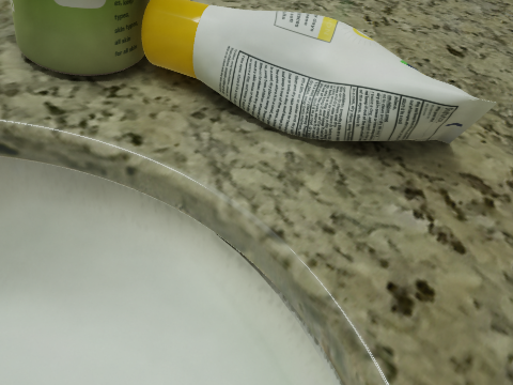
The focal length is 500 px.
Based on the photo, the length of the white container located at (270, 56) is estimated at 0.13 m.
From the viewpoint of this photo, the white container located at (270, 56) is 0.23 m away.
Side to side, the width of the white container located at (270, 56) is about 0.05 m.
